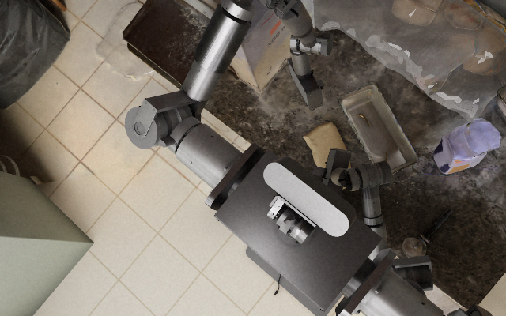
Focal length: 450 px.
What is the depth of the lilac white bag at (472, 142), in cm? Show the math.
Actual span ≈ 19.9 cm
Edges: (435, 161), (498, 130)
Span in the image = √((498 - 435)² + (161 - 130)²) = 70 px
Depth = focal length × actual span / span in the image = 450 × 19.9 / 70 = 127.9 cm
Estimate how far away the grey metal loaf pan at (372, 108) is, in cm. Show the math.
Actual span ≈ 29.5 cm
Edges: (354, 90), (400, 170)
Span in the image = √((400 - 354)² + (170 - 90)²) = 92 px
Depth = focal length × actual span / span in the image = 450 × 29.5 / 92 = 144.3 cm
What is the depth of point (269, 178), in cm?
70.8
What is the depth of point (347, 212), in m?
0.67
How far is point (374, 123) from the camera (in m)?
1.49
